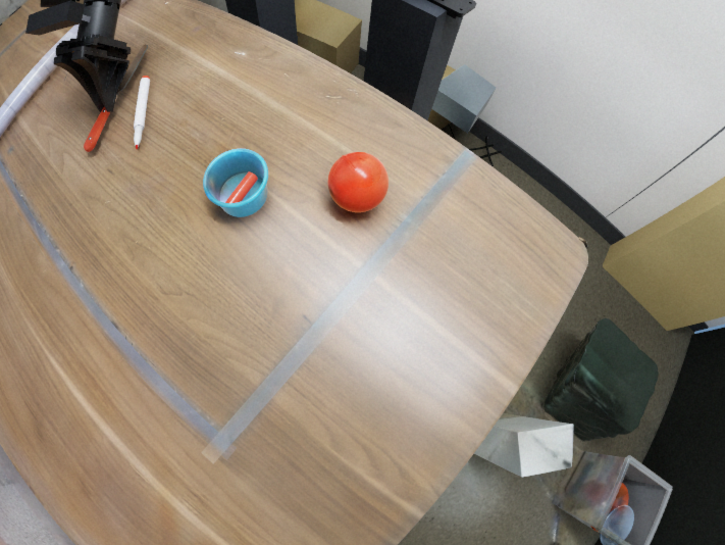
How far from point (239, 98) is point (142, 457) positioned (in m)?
0.475

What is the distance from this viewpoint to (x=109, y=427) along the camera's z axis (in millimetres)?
339

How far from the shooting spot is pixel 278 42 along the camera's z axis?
50.2cm

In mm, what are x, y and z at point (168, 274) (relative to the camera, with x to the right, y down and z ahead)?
(-223, 2, 393)

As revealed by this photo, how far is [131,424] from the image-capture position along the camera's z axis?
34.3 centimetres

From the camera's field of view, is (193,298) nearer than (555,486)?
Yes

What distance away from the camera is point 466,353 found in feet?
1.291

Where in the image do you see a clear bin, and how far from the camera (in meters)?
[601,501], 0.879 meters

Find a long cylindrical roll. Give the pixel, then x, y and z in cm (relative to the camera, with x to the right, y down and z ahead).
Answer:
(27, 85), at (-61.3, -34.5, 43.0)

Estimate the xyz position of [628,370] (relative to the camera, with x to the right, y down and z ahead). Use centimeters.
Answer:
(86.3, 31.7, 97.7)

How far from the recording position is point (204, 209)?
0.417 m

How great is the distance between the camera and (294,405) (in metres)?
0.366

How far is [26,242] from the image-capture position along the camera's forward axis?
38.7 centimetres

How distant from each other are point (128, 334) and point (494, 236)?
1.466 ft

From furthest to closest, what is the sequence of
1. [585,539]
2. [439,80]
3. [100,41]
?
1. [585,539]
2. [439,80]
3. [100,41]

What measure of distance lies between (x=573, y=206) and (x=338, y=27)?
4.092 ft

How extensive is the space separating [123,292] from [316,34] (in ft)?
4.395

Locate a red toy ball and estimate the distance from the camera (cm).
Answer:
(361, 187), 37.1 cm

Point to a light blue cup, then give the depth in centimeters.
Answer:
(239, 159), 40.6 centimeters

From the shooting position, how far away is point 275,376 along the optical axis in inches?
14.69

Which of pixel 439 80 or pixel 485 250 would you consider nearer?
pixel 485 250
